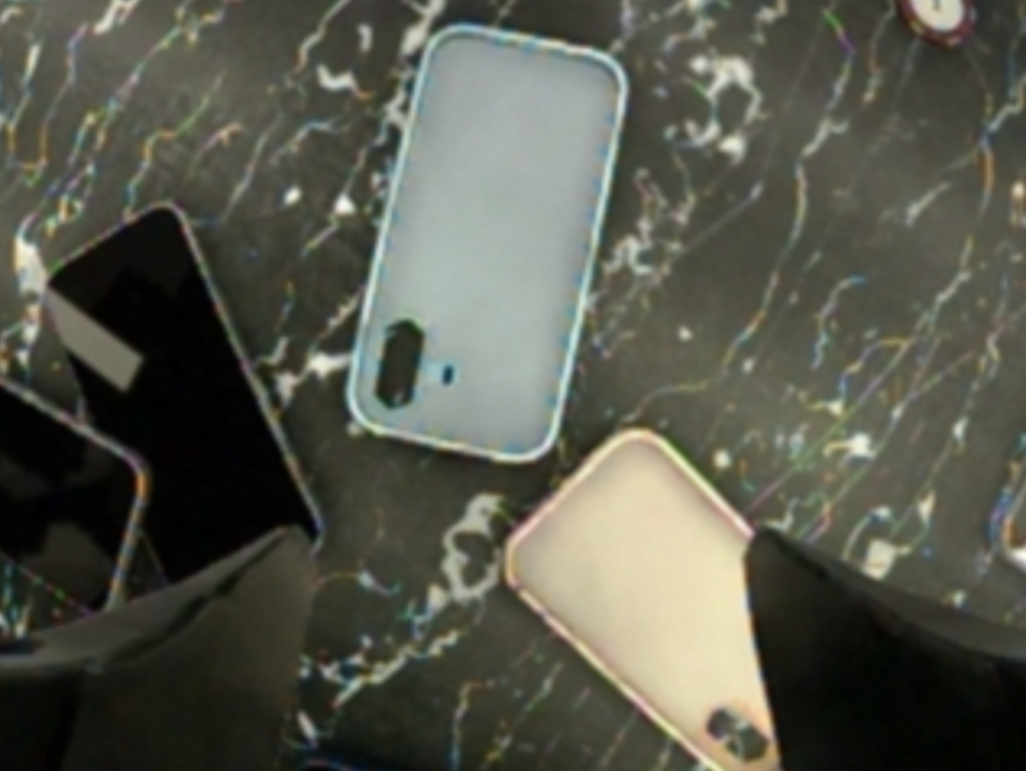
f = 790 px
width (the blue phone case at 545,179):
7.7 cm
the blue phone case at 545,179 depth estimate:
28.4 cm
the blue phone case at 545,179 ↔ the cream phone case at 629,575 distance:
14.8 cm
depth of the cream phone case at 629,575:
28.2 cm
